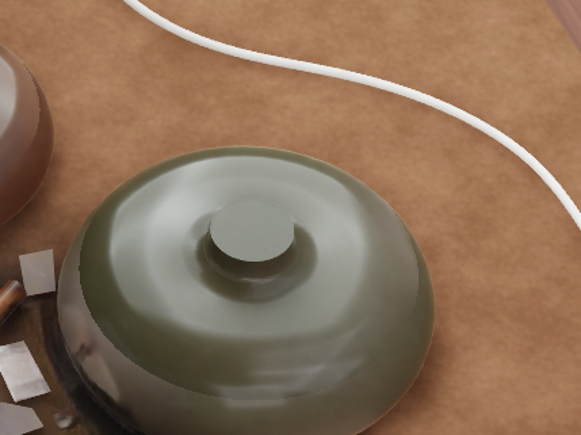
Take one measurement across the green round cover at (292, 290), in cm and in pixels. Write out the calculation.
True span ≈ 17.7 cm
Edge pixels: (58, 290), (433, 290)
Apparent span = 433 − 58 = 375 px
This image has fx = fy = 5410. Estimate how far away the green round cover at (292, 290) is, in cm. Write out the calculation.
Depth = focal length × true span / apparent span = 5410 × 17.7 / 375 = 255.4 cm
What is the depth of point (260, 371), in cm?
250.4
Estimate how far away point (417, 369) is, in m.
2.552
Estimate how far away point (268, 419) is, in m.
2.505
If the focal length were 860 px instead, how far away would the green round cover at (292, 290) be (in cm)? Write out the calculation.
Depth = focal length × true span / apparent span = 860 × 17.7 / 375 = 40.6 cm
